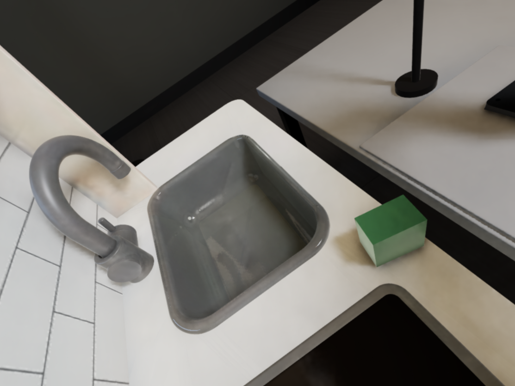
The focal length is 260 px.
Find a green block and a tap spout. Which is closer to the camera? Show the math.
Green block: at (377, 227), depth ≈ 18.0 cm
Tap spout: at (39, 184), depth ≈ 21.8 cm
Depths: 18.0 < 21.8
Closer: green block
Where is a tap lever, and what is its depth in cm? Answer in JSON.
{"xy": [108, 225], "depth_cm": 28.9}
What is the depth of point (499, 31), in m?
0.49
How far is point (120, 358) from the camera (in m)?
0.23
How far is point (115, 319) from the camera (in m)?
0.26
